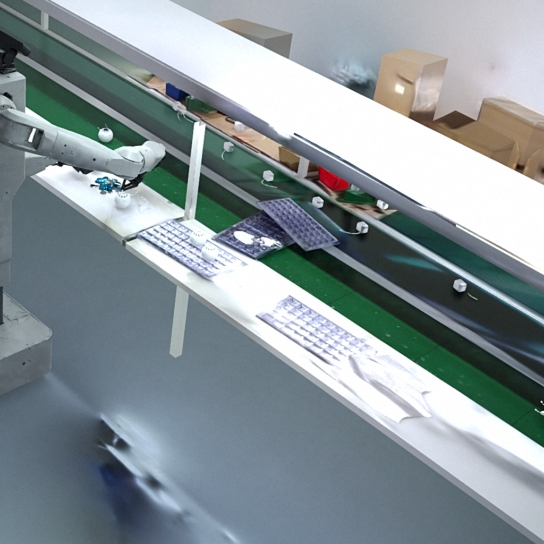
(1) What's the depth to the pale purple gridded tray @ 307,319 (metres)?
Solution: Roughly 3.58 m
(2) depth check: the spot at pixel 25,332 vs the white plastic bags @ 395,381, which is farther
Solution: The spot at pixel 25,332
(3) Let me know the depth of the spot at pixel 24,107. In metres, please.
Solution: Roughly 3.60 m
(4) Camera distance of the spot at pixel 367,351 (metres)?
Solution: Roughly 3.47 m
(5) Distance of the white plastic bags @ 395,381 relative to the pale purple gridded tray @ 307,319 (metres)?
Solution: Roughly 0.43 m
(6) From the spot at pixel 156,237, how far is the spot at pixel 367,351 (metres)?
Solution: Roughly 0.98 m
